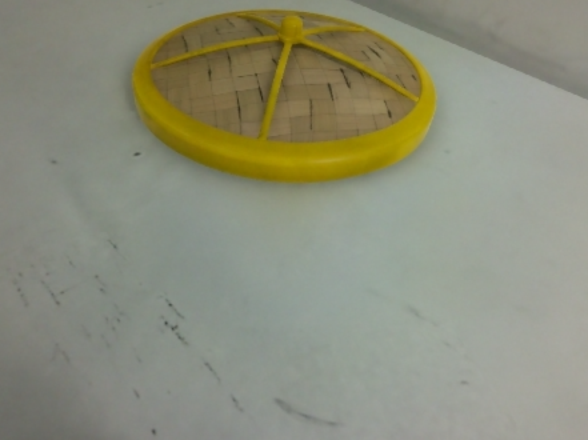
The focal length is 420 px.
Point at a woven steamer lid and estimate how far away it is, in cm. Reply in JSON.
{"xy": [304, 66], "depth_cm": 28.5}
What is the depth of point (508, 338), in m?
0.18
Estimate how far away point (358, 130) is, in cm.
25.4
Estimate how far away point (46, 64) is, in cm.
32.1
